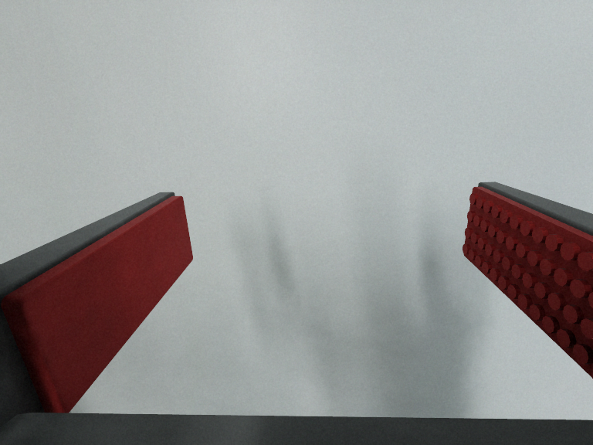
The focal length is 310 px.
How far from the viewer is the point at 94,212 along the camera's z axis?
0.20 m

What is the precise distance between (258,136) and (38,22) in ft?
0.43

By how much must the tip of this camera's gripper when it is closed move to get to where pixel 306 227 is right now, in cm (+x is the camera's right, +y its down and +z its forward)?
(-0.2, 0.7, 9.2)

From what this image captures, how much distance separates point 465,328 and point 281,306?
0.13 m

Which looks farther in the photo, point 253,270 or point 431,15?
point 253,270

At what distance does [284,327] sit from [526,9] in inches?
9.08

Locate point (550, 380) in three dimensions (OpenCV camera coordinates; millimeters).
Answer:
(187, 116, 232)

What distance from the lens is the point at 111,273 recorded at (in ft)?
0.20

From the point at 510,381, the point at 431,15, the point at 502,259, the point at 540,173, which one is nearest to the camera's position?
the point at 502,259

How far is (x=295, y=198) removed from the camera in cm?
19.4

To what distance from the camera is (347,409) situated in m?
0.25

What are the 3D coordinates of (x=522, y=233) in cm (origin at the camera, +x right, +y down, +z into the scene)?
(4.8, 0.2, 6.7)

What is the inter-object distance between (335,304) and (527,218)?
6.45 inches

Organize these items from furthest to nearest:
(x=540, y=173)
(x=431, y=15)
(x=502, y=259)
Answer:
(x=540, y=173)
(x=431, y=15)
(x=502, y=259)

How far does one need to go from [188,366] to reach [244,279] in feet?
0.30

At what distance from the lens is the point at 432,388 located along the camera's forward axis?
9.41 inches

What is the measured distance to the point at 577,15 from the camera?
0.514 feet

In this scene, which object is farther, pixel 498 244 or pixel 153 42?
pixel 153 42

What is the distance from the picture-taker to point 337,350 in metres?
0.23

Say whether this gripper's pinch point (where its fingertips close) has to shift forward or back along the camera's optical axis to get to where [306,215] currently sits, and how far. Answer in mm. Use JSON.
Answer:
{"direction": "forward", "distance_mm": 90}

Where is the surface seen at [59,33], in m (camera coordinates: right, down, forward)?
(-0.128, -0.102, 0.170)

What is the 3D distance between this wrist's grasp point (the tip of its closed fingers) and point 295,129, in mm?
89

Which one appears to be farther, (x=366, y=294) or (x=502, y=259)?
(x=366, y=294)

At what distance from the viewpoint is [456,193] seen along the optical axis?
0.19m

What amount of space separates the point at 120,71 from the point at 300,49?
0.331ft

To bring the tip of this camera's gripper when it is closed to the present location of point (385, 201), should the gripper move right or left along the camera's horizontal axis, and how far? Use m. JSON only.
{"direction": "right", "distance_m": 0.046}

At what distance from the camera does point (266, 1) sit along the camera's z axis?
6.32 inches
